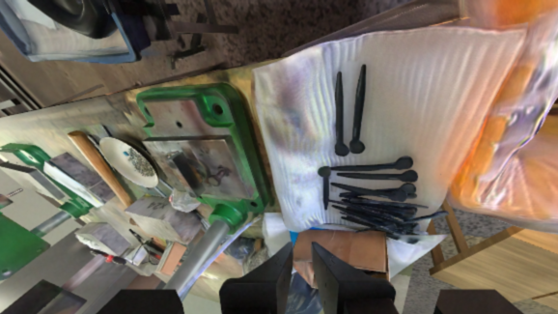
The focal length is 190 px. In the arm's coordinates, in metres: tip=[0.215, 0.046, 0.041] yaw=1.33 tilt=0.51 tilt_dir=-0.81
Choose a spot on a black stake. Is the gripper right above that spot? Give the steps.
Black stake: at (322, 170)
Going straight down, the gripper lands at: (324, 168)
Offset right in the image ≈ -0.002 m
Offset up in the image ≈ -0.003 m
Image right, in the arm's axes = (cos(yaw), sin(yaw)) = (cos(1.33), sin(1.33)) = (0.238, 0.971)
Image up, in the arm's axes = (-sin(yaw), cos(yaw)) = (-0.971, 0.238)
Move = offset right * image right + offset up * image up = -0.002 * (0.238, 0.971) + (-0.003) * (-0.971, 0.238) = (0.002, -0.003) m
New position = tip + move = (0.215, 0.046) + (0.002, -0.003) = (0.217, 0.043) m
Distance to move = sqrt(0.002^2 + (-0.003)^2) = 0.004 m
Lined up (within 0.02 m)? 0.004 < 0.02, so yes
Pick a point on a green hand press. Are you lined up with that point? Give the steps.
Green hand press: at (194, 135)
Going straight down, the gripper lands at: (324, 168)
Offset right in the image ≈ -0.175 m
Offset up in the image ≈ 0.031 m
Image right, in the arm's axes = (cos(yaw), sin(yaw)) = (cos(1.33), sin(1.33)) = (0.238, 0.971)
Image up, in the arm's axes = (-sin(yaw), cos(yaw)) = (-0.971, 0.238)
Move = offset right * image right + offset up * image up = -0.175 * (0.238, 0.971) + 0.031 * (-0.971, 0.238) = (-0.072, -0.163) m
New position = tip + move = (0.215, 0.046) + (-0.072, -0.163) = (0.143, -0.117) m
Distance to move = sqrt((-0.072)^2 + (-0.163)^2) = 0.178 m
Lined up (within 0.02 m)? 0.178 >= 0.02, so no
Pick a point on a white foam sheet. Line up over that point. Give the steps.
White foam sheet: at (448, 84)
Going straight down, the gripper lands at: (324, 168)
Offset right in the image ≈ 0.089 m
Offset up in the image ≈ 0.114 m
Image right, in the arm's axes = (cos(yaw), sin(yaw)) = (cos(1.33), sin(1.33)) = (0.238, 0.971)
Image up, in the arm's axes = (-sin(yaw), cos(yaw)) = (-0.971, 0.238)
Move = offset right * image right + offset up * image up = 0.089 * (0.238, 0.971) + 0.114 * (-0.971, 0.238) = (-0.090, 0.114) m
New position = tip + move = (0.215, 0.046) + (-0.090, 0.114) = (0.125, 0.160) m
Distance to move = sqrt((-0.090)^2 + 0.114^2) = 0.145 m
Lined up before the move (within 0.02 m)? 0.145 >= 0.02, so no
